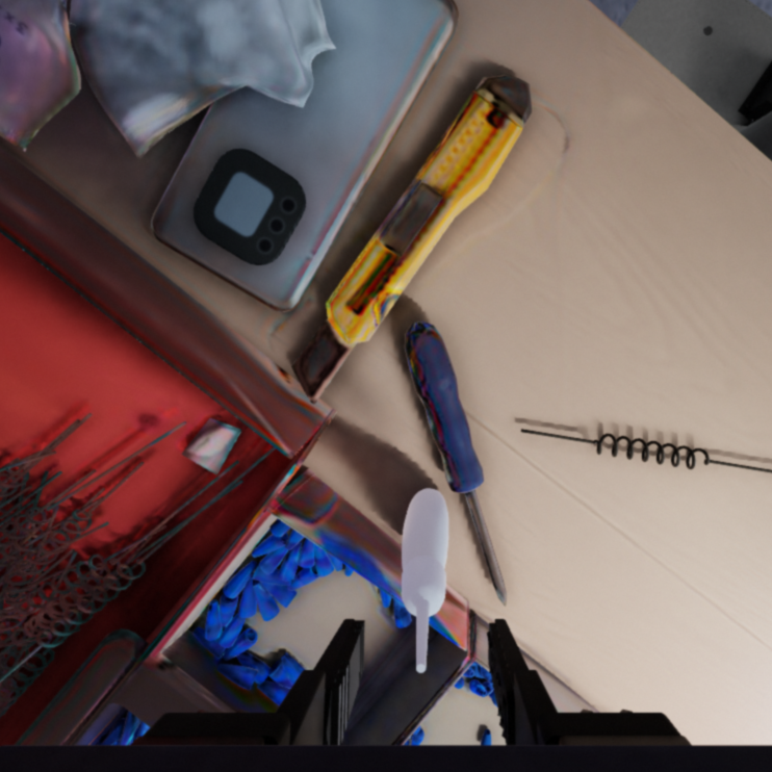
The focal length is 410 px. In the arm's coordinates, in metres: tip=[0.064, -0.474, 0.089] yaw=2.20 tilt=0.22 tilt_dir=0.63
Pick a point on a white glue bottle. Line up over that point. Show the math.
White glue bottle: at (432, 531)
Going straight down, the gripper lands at: (425, 617)
Gap right in the picture ~ 0.003 m
Gap up in the picture ~ 0.020 m
Picture right, in the arm's axes = (cos(yaw), sin(yaw)) = (cos(2.20), sin(2.20)) = (-0.589, 0.808)
Picture up, in the arm's axes = (-sin(yaw), cos(yaw)) = (-0.808, -0.589)
Move = gap right * picture right + gap up * picture up = 0.003 * (-0.589, 0.808) + 0.020 * (-0.808, -0.589) = (-0.018, -0.009) m
Target = tip + move = (0.064, -0.474) + (-0.018, -0.009) = (0.046, -0.483) m
Length of the move = sqrt((-0.018)**2 + (-0.009)**2) = 0.02012 m
Lined up before moving (within 0.02 m)? 0.02012 >= 0.02, so no
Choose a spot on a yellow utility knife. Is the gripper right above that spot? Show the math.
Yellow utility knife: at (374, 296)
Going straight down, the gripper lands at: (425, 617)
Gap right in the picture ~ -0.025 m
Gap up in the picture ~ 0.125 m
Picture right, in the arm's axes = (cos(yaw), sin(yaw)) = (cos(2.20), sin(2.20)) = (-0.589, 0.808)
Picture up, in the arm's axes = (-sin(yaw), cos(yaw)) = (-0.808, -0.589)
Move = gap right * picture right + gap up * picture up = -0.025 * (-0.589, 0.808) + 0.125 * (-0.808, -0.589) = (-0.086, -0.094) m
Target = tip + move = (0.064, -0.474) + (-0.086, -0.094) = (-0.022, -0.568) m
Length of the move = sqrt((-0.086)**2 + (-0.094)**2) = 0.127 m
Lined up (within 0.02 m)? 0.127 >= 0.02, so no
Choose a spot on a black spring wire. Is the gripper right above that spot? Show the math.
Black spring wire: at (644, 452)
Going straight down, the gripper lands at: (425, 617)
Gap right in the picture ~ 0.113 m
Gap up in the picture ~ 0.044 m
Picture right, in the arm's axes = (cos(yaw), sin(yaw)) = (cos(2.20), sin(2.20)) = (-0.589, 0.808)
Picture up, in the arm's axes = (-sin(yaw), cos(yaw)) = (-0.808, -0.589)
Move = gap right * picture right + gap up * picture up = 0.113 * (-0.589, 0.808) + 0.044 * (-0.808, -0.589) = (-0.102, 0.065) m
Target = tip + move = (0.064, -0.474) + (-0.102, 0.065) = (-0.038, -0.409) m
Length of the move = sqrt((-0.102)**2 + 0.065**2) = 0.121 m
Lined up (within 0.02 m)? 0.121 >= 0.02, so no
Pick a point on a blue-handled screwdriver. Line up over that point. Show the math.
Blue-handled screwdriver: at (456, 444)
Going straight down, the gripper lands at: (425, 617)
Gap right in the picture ~ 0.014 m
Gap up in the picture ~ 0.053 m
Picture right, in the arm's axes = (cos(yaw), sin(yaw)) = (cos(2.20), sin(2.20)) = (-0.589, 0.808)
Picture up, in the arm's axes = (-sin(yaw), cos(yaw)) = (-0.808, -0.589)
Move = gap right * picture right + gap up * picture up = 0.014 * (-0.589, 0.808) + 0.053 * (-0.808, -0.589) = (-0.051, -0.020) m
Target = tip + move = (0.064, -0.474) + (-0.051, -0.020) = (0.013, -0.494) m
Length of the move = sqrt((-0.051)**2 + (-0.020)**2) = 0.055 m
Lined up before moving (within 0.02 m)? 0.055 >= 0.02, so no
